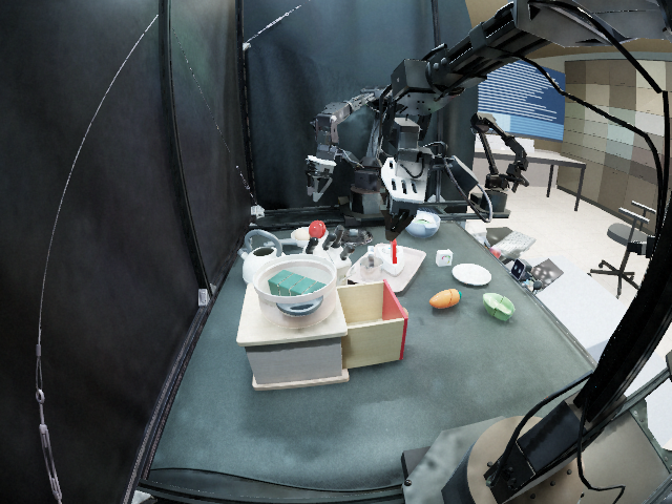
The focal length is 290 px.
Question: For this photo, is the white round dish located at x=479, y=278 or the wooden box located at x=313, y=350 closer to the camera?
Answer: wooden box

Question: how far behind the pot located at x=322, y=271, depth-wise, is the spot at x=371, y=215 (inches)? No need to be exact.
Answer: 21

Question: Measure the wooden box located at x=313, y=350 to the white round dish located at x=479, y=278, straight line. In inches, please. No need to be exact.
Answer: 19

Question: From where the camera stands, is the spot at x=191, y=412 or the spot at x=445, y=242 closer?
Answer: spot at x=191, y=412

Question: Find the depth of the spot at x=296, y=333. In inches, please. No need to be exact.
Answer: 15

